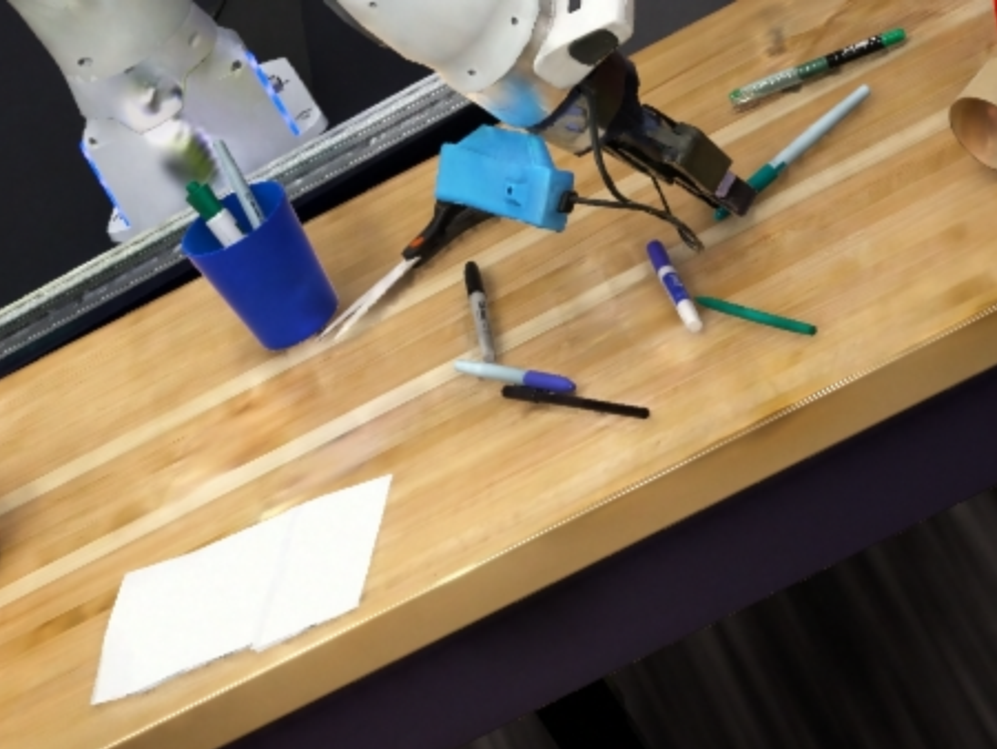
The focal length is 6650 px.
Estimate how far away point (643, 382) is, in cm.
429.7
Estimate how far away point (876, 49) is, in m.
4.49
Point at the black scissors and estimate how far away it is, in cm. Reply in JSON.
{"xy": [430, 238], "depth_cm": 460.2}
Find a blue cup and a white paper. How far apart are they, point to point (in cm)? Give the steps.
Blue cup: at (284, 275), depth: about 458.1 cm
White paper: at (289, 579), depth: about 433.2 cm
Offset across the image: about 20.5 cm
Depth offset = 458.1 - 433.2 = 24.9 cm
Total distance = sqrt(offset across the image^2 + depth offset^2) = sqrt(20.5^2 + 24.9^2) = 32.3 cm
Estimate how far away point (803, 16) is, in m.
4.60
